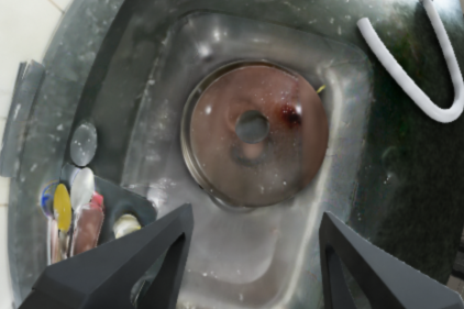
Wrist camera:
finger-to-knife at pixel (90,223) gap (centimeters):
23
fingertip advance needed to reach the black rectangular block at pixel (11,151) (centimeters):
5
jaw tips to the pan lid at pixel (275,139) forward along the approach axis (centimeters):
22
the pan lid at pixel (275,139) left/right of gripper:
right
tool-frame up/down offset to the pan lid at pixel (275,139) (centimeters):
6 down
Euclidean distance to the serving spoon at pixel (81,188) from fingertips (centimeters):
26
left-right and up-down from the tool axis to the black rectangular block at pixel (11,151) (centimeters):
27 left, 0 up
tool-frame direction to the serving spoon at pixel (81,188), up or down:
down
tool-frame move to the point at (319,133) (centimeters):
8 right, 6 down, 25 forward
